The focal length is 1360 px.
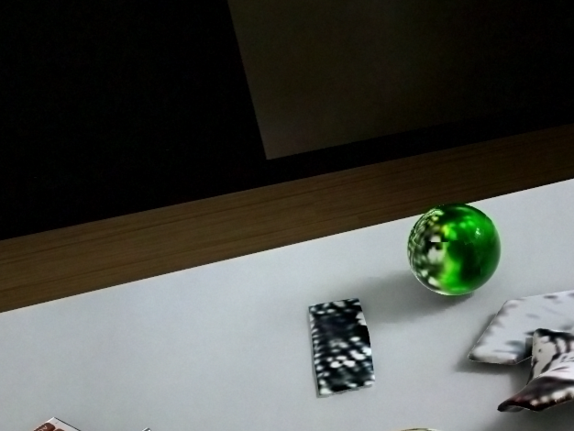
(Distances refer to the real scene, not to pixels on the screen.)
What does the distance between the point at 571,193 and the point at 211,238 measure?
1.696 metres

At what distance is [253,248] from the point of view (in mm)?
2618

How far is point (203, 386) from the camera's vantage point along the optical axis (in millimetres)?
912

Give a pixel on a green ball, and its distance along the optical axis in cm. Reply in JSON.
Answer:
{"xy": [440, 259], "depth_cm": 91.1}

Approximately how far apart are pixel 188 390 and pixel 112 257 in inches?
71.70

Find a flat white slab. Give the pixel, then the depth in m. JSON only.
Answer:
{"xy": [513, 316], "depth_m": 0.888}

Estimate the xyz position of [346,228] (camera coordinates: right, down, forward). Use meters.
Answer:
(0.113, 0.026, 2.606)

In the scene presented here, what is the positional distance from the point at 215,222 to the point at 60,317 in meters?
1.714

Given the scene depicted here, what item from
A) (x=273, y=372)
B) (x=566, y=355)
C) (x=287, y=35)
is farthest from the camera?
(x=287, y=35)

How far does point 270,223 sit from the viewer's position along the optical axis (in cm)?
269.2

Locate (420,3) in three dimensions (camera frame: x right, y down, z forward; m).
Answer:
(0.254, -0.404, 2.585)

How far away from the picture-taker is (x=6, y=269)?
9.068 ft

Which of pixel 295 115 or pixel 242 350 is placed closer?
pixel 242 350

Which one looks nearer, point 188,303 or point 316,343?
point 316,343

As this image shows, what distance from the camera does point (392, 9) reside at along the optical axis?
101.97 inches

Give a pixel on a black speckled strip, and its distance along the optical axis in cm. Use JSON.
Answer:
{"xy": [340, 370], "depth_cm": 88.9}

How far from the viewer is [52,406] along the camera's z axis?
930 mm

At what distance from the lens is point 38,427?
0.880 metres

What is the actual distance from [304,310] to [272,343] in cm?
4.2

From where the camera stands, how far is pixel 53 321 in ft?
3.387
